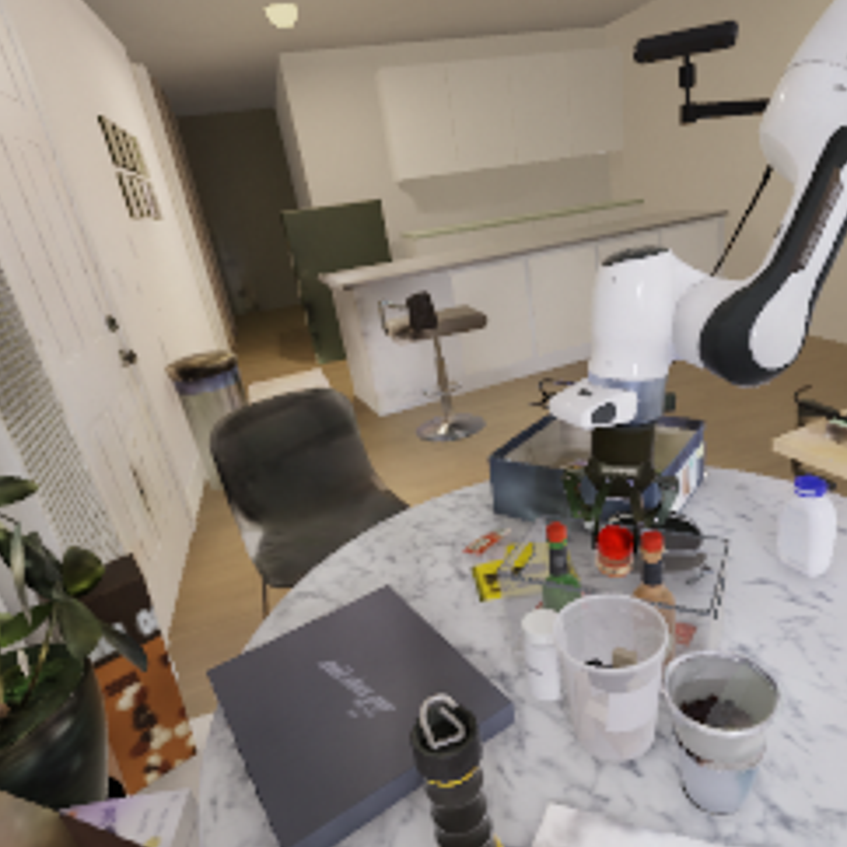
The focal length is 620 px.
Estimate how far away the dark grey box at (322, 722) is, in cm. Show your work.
Actual size: about 26.5 cm
Opposite edges: (249, 773), (444, 639)
Apparent size = sqrt((444 - 249)^2 + (773 - 639)^2) = 237 px
Depth = focal length * actual size / apparent size = 620 * 26.5 / 237 = 69.3 cm
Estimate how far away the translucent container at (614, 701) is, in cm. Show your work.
Actual size: about 16.3 cm
Opposite edges: (610, 595), (610, 758)
Apparent size = 758 - 595 = 163 px
Depth = focal length * actual size / apparent size = 620 * 16.3 / 163 = 62.0 cm
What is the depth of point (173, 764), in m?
0.896
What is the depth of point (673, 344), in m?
0.679
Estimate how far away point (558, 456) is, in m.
1.331
